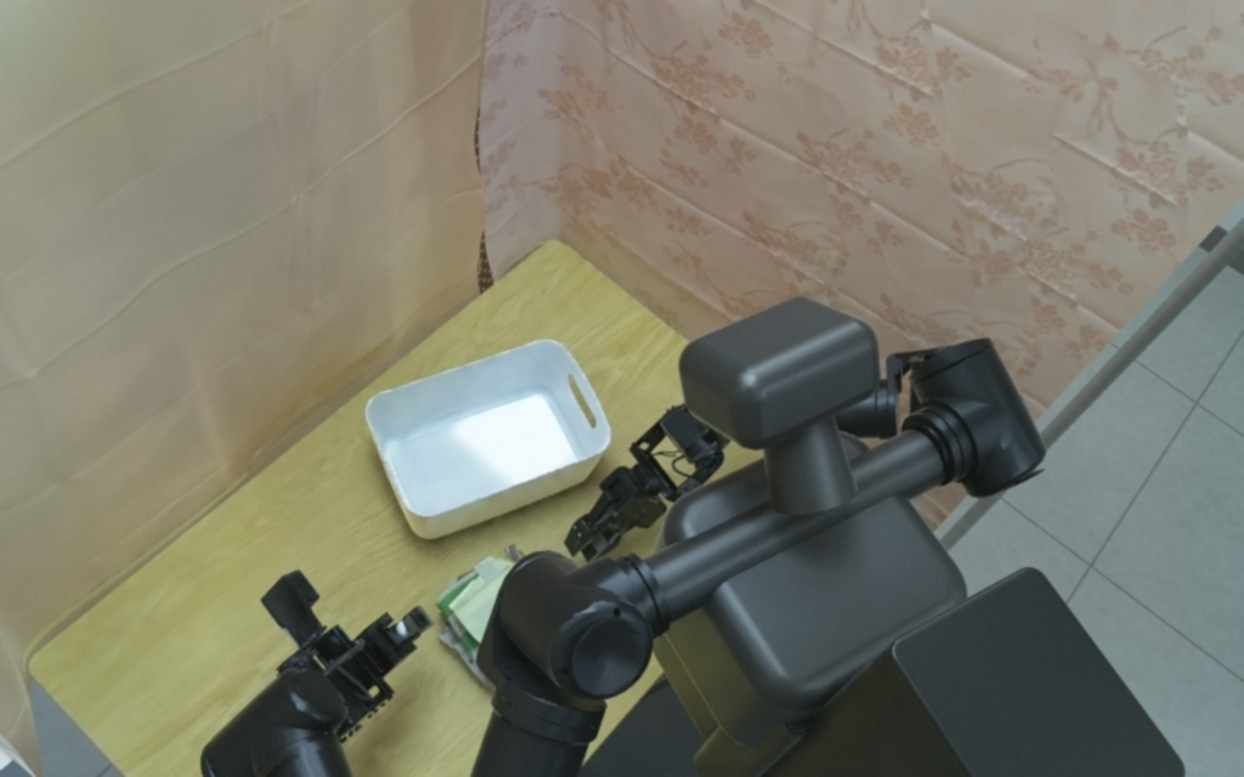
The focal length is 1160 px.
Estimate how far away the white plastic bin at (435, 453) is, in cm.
164.9
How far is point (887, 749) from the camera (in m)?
0.884
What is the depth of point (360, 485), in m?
1.640
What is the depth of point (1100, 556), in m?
2.628
